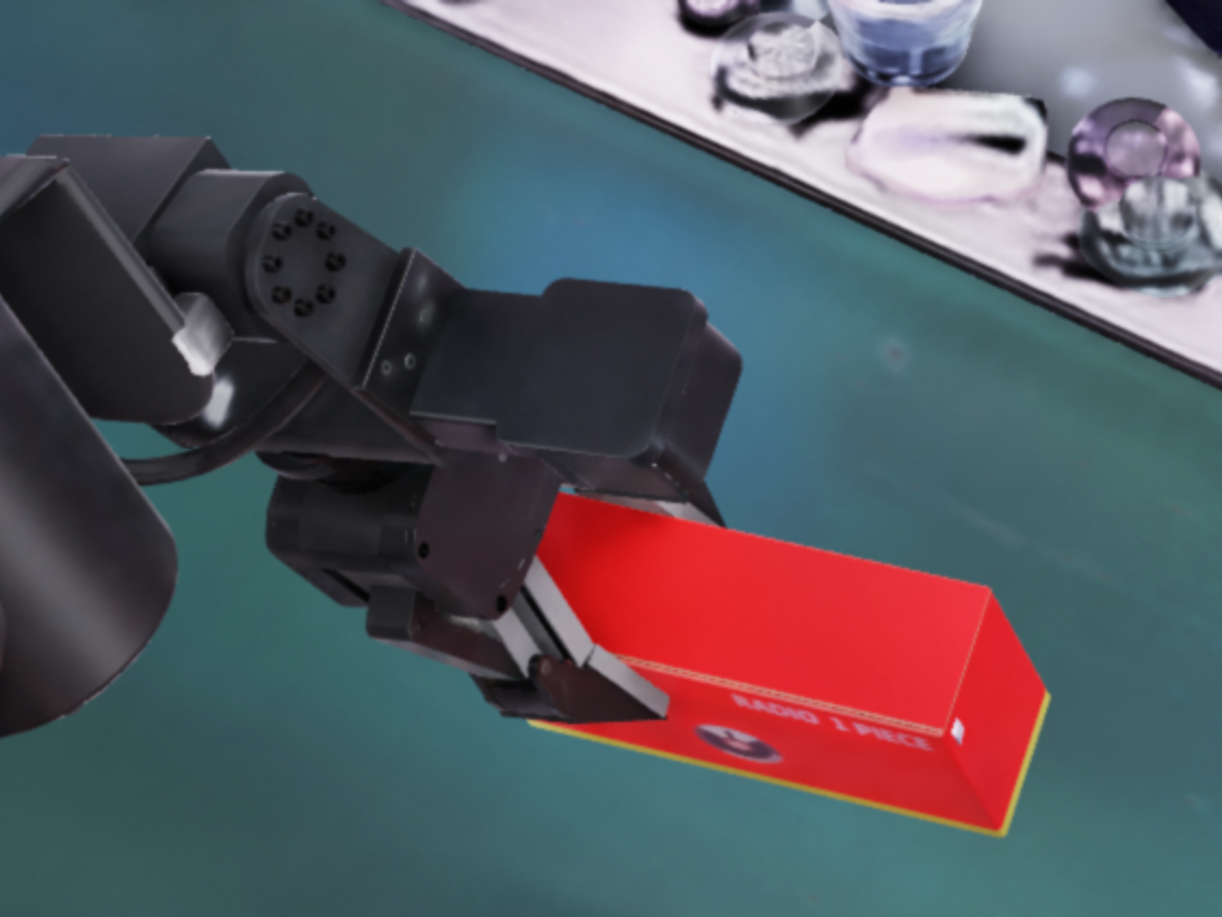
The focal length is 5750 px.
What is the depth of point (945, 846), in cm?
177.2
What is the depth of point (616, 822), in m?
1.781
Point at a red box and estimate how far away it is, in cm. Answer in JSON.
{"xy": [733, 631], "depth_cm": 155.5}
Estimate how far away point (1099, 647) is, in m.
1.809
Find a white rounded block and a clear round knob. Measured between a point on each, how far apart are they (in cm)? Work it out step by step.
White rounded block: at (967, 155), depth ≈ 190.0 cm
Clear round knob: at (765, 89), depth ≈ 192.0 cm
Gap in the image plane ≈ 7.0 cm
Depth gap = 192.0 - 190.0 = 2.0 cm
Total distance = sqrt(gap in the image plane^2 + depth gap^2) = sqrt(7.0^2 + 2.0^2) = 7.3 cm
